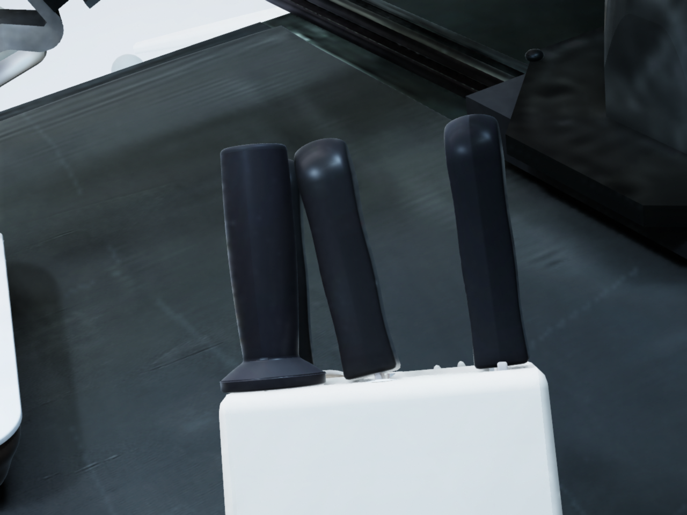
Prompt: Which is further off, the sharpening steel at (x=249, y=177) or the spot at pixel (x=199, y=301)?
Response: the spot at pixel (x=199, y=301)

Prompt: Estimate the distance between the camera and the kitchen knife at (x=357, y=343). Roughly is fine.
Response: approximately 35cm

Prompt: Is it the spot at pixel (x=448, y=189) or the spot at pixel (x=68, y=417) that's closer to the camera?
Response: the spot at pixel (x=68, y=417)

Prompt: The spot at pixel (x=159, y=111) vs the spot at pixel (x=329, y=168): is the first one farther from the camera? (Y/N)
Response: Y

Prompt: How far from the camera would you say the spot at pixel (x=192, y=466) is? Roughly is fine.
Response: approximately 56cm

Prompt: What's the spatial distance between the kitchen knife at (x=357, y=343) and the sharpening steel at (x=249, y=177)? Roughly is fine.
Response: approximately 4cm

